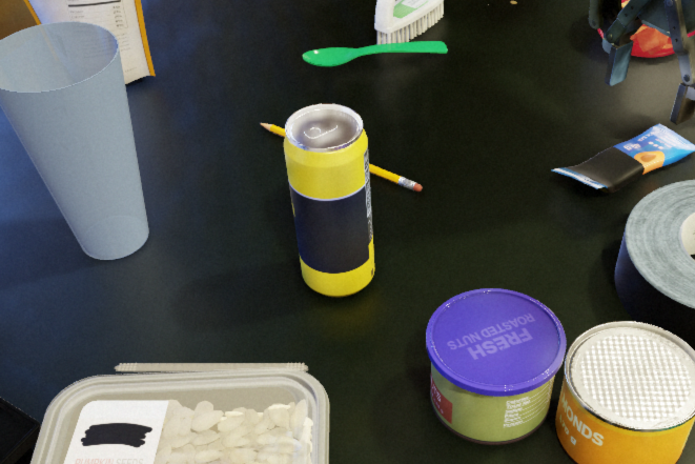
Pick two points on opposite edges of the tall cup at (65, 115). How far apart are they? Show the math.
True size: about 18.0 cm
Endpoints: (51, 23), (88, 255)
Size in pixels = sqrt((88 - 51)^2 + (255 - 23)^2) = 235 px
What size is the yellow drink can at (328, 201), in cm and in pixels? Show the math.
True size: about 14.8 cm
Endpoints: (323, 103), (334, 296)
Size in pixels = sqrt((334 - 323)^2 + (296 - 103)^2) = 193 px
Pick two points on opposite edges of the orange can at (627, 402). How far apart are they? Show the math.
True size: about 8.3 cm
Endpoints: (563, 376), (691, 428)
Size in pixels = sqrt((691 - 563)^2 + (428 - 376)^2) = 138 px
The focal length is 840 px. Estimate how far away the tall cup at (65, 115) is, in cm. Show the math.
Depth = focal length * true size / size in pixels = 840 * 18.0 / 235 = 64.3 cm
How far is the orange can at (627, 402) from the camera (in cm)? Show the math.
Depth = focal length * true size / size in pixels = 840 * 8.3 / 138 = 50.5 cm
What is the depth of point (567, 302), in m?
0.656
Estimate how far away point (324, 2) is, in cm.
99.0
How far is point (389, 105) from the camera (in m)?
0.843
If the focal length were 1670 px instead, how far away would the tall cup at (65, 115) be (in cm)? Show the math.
Depth = focal length * true size / size in pixels = 1670 * 18.0 / 235 = 127.9 cm
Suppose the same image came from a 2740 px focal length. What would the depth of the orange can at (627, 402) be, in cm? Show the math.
Depth = focal length * true size / size in pixels = 2740 * 8.3 / 138 = 164.8 cm
